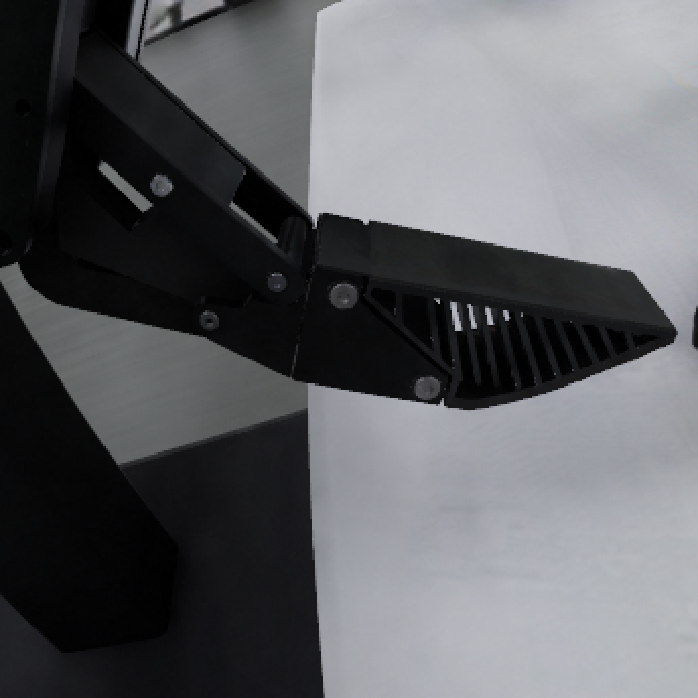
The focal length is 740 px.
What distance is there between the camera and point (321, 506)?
8.26 inches

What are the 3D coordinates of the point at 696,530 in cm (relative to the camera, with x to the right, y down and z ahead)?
(7.8, 4.4, 15.3)

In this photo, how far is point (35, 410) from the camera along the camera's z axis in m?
0.696

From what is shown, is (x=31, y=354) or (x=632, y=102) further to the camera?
(x=31, y=354)

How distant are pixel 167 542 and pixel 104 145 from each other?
2.744 feet

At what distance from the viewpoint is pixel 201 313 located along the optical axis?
0.423ft

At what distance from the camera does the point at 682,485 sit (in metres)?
0.164

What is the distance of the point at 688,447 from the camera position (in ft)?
0.566

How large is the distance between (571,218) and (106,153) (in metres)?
0.214

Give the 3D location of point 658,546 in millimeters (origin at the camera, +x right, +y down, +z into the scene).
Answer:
(69, 47, 155)

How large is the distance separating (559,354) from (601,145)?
0.730 feet

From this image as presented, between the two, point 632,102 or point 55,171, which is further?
point 632,102

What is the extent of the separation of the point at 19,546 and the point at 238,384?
3.383 feet

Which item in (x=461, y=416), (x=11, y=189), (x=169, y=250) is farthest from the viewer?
(x=461, y=416)

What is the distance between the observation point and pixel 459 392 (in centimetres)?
14.0

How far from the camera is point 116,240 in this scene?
0.125 meters

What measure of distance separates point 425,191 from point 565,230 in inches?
3.73

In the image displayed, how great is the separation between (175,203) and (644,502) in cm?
12.6

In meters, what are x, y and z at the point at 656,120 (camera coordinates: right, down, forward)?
(0.149, -0.111, 0.326)

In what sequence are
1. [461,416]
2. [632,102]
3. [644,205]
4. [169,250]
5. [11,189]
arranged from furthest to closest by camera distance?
1. [632,102]
2. [644,205]
3. [461,416]
4. [169,250]
5. [11,189]

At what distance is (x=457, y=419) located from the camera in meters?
0.217

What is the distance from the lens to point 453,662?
15.4 cm

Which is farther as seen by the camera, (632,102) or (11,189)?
(632,102)
